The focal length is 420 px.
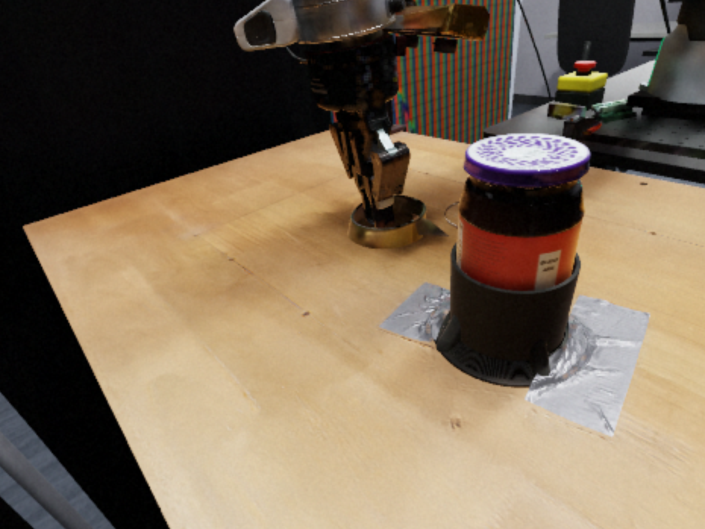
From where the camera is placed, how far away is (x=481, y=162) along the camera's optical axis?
223mm

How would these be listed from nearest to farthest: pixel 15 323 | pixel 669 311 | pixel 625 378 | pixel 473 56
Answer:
pixel 625 378 < pixel 669 311 < pixel 15 323 < pixel 473 56

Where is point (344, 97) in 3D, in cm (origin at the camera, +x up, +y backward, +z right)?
(13.5, -34.2, -0.6)

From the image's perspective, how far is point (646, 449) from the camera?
21.7 cm

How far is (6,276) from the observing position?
58.3 centimetres

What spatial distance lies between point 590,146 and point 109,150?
765 mm

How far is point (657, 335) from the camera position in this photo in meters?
0.28

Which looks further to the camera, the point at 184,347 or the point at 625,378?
the point at 184,347

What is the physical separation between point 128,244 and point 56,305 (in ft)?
0.78

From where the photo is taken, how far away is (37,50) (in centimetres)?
57.4

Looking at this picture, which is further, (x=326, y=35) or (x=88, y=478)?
(x=88, y=478)

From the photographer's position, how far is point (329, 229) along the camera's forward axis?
0.48m

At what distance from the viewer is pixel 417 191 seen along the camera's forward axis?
54.1 cm

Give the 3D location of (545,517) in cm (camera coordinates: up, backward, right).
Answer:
(-12.1, -19.5, 9.2)

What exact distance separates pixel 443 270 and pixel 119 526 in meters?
0.84

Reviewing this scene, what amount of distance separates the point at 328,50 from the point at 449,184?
0.27m

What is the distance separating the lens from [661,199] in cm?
45.4
